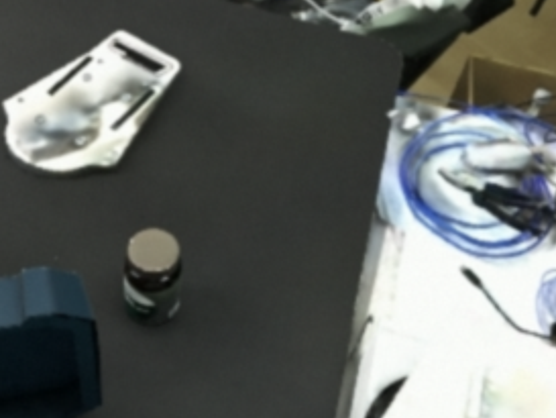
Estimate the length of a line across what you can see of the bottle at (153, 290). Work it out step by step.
Real size ≈ 6.0 cm
Opposite edges: (124, 290), (179, 290)
Size in the image = 179 − 124 = 55 px
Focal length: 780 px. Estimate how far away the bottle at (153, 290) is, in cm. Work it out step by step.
Depth = focal length × real size / size in the image = 780 × 6.0 / 55 = 85.1 cm
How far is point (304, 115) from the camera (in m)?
1.143
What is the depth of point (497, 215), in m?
1.078
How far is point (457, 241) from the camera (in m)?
1.054
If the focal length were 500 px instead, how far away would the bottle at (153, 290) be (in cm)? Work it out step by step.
Depth = focal length × real size / size in the image = 500 × 6.0 / 55 = 54.5 cm
